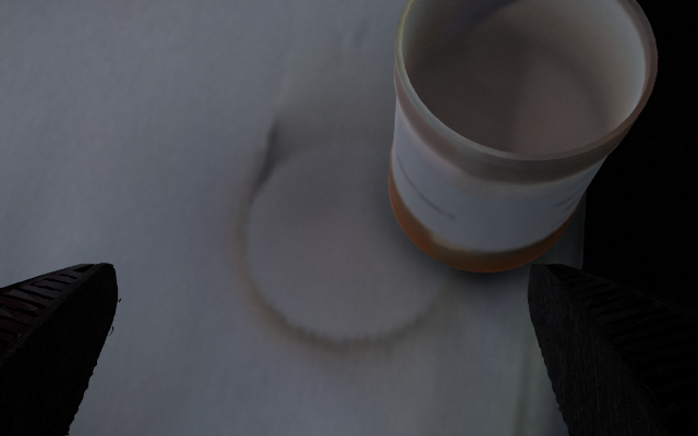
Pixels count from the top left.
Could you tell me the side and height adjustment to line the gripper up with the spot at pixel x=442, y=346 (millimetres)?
35 mm right; 64 mm down
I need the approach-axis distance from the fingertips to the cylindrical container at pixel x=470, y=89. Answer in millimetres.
approx. 66 mm
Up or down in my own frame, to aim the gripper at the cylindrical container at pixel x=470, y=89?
up
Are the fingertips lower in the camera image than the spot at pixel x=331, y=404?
no
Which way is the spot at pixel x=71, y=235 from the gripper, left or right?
left
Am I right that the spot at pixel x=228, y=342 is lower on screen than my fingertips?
yes
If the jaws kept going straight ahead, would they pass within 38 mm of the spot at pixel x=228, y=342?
no
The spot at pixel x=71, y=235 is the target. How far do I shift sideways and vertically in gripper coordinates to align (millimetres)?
90 mm left; 41 mm down
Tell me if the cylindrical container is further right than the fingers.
yes
